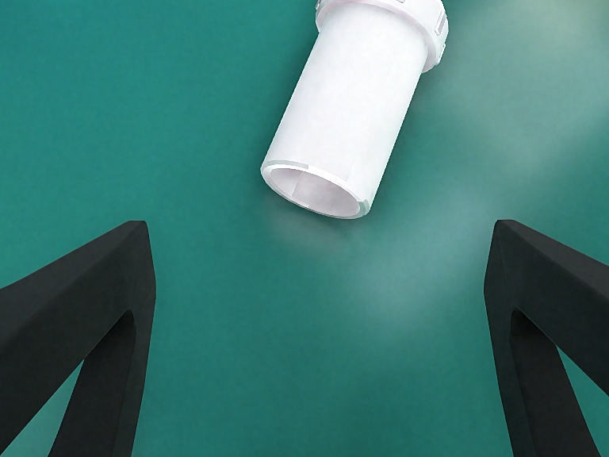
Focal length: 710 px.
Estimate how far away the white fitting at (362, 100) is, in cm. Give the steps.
Physical span ≈ 2.4 cm
Edge pixels: (299, 79), (405, 115)
Span in the image = √((405 - 299)² + (115 - 79)²) = 112 px
Distance = focal length × physical span / span in the image = 710 × 2.4 / 112 = 15.2 cm
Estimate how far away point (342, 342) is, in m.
0.15
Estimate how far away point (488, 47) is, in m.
0.18
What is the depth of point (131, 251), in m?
0.10
